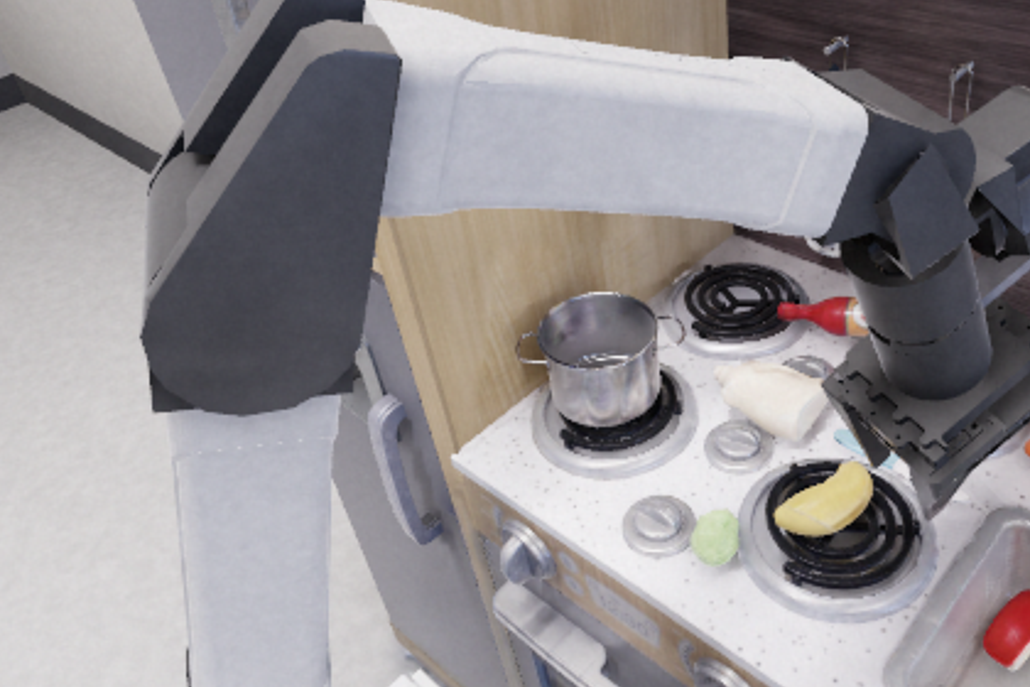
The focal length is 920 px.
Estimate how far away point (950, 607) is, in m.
0.586
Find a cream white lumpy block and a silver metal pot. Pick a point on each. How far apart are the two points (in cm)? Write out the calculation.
Cream white lumpy block: pixel (759, 396), depth ~ 70.9 cm
Silver metal pot: pixel (579, 334), depth ~ 76.9 cm
Gap in the image plane ~ 14.6 cm
Depth gap = 76.9 - 70.9 = 6.0 cm
Straight-line distance = sqrt(gap in the image plane**2 + depth gap**2) = sqrt(14.6**2 + 6.0**2) = 15.8 cm
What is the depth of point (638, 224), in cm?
82.6
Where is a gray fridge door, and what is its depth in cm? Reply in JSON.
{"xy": [391, 472], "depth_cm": 77.9}
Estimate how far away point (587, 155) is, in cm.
31.6
